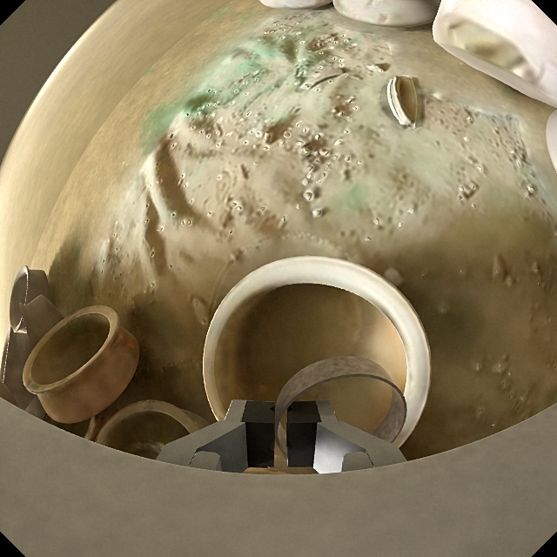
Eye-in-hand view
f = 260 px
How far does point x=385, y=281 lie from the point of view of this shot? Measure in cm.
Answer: Around 12 centimetres
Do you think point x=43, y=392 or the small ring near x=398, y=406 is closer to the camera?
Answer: The small ring near x=398, y=406
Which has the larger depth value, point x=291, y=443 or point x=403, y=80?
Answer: Point x=403, y=80
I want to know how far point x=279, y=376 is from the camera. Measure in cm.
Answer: Around 19 centimetres
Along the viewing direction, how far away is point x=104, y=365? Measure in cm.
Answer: Around 18 centimetres
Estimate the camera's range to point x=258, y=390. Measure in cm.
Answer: Around 18 centimetres
